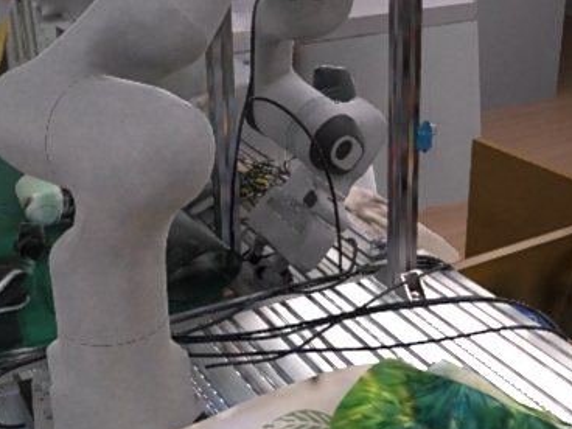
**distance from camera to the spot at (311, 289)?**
4.2ft

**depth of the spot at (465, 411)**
3.1ft

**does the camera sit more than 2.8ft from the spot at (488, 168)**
yes

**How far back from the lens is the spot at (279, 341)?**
3.8ft

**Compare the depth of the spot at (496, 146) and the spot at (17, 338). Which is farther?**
the spot at (496, 146)

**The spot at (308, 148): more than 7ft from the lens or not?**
no

